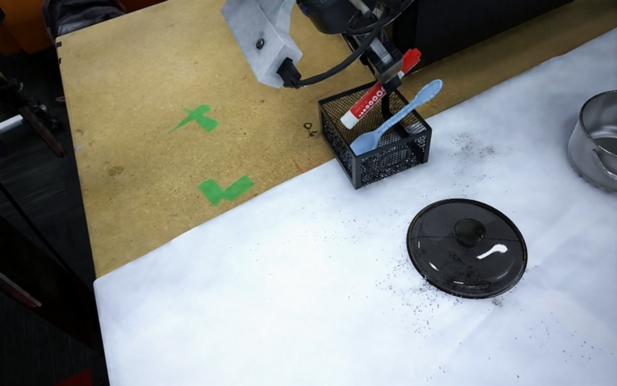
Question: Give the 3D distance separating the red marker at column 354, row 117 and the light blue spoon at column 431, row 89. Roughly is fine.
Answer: ~10 cm

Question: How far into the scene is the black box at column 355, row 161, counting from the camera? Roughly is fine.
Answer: ~47 cm

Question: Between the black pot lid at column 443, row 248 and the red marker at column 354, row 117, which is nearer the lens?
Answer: the black pot lid

